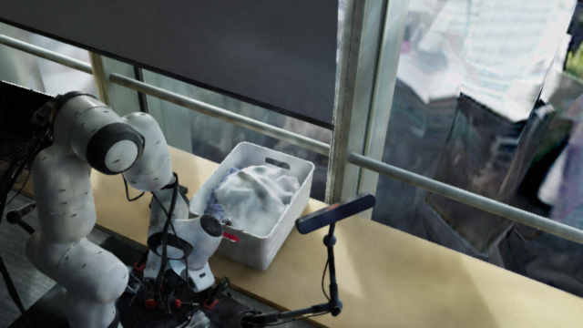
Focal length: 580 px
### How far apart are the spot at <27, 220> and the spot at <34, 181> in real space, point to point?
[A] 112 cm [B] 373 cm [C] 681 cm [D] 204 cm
D

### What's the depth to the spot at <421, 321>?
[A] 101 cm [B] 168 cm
B

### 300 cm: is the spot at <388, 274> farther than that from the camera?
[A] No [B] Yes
A

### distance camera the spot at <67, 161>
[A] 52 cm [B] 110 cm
B

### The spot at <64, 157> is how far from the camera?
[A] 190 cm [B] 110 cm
B

